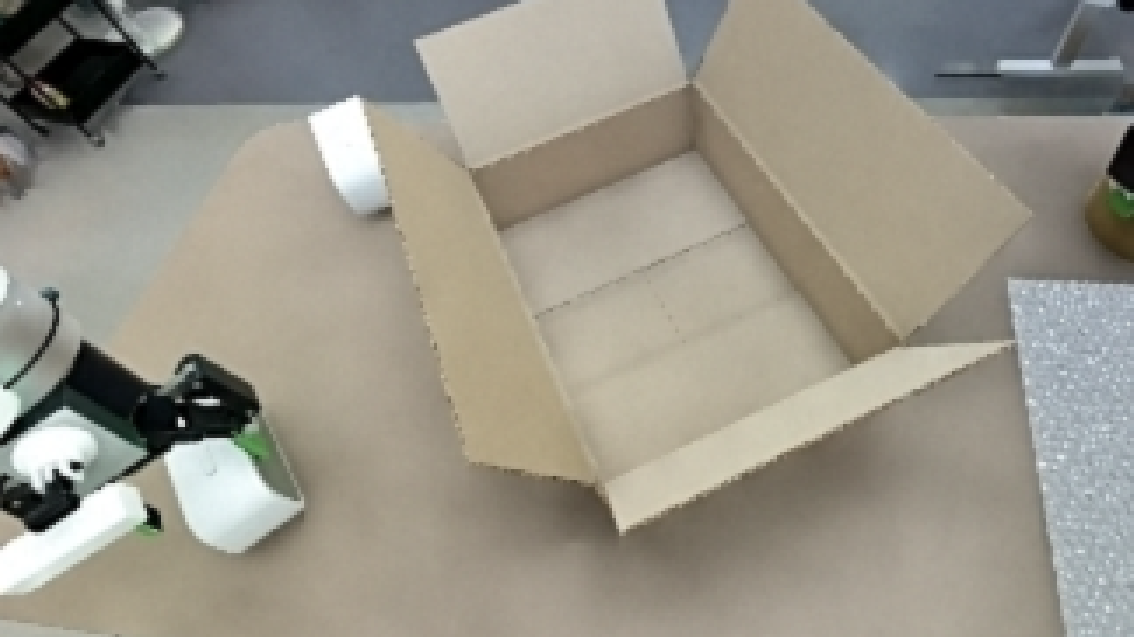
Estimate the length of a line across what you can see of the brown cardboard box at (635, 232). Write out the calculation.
Physical size ≈ 36.7 cm
Edge pixels: (427, 331), (912, 101)
Apparent size = √((912 - 427)² + (331 - 101)²) = 537 px
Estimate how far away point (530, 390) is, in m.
0.44
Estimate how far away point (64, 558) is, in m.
0.34
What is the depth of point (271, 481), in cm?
53.7
